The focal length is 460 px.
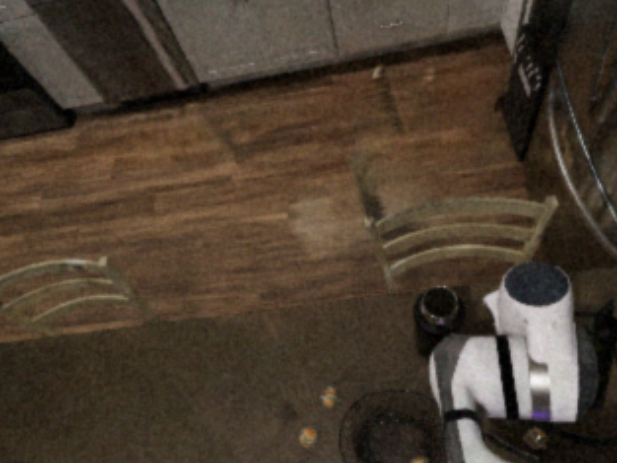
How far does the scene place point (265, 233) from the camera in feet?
7.60

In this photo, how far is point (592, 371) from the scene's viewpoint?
0.49 meters

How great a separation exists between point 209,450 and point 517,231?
87.9 cm

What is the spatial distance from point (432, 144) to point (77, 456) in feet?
6.64

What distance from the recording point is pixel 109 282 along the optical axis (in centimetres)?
131.7

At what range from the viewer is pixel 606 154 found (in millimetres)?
1256

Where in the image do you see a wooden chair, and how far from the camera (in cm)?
(131, 298), 133.7 cm

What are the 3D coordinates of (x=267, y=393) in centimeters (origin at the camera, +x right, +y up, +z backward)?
(-8.5, -35.3, -97.8)

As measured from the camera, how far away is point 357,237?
7.171 ft

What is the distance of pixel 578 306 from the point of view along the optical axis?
0.93 meters

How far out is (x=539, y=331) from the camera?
1.645 feet

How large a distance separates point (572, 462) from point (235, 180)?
2071mm

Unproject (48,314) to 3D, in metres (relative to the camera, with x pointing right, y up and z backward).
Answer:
(-0.803, -0.264, -1.435)

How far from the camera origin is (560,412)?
19.10 inches
